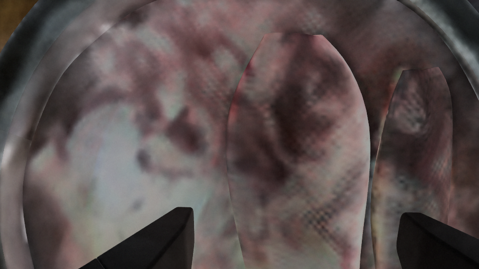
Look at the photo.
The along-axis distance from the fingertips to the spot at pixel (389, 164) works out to 1 inch.
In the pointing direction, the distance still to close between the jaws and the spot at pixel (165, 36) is 2 inches.
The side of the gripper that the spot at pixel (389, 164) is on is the right.
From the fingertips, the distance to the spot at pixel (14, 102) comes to 3 inches.
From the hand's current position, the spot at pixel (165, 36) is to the left.
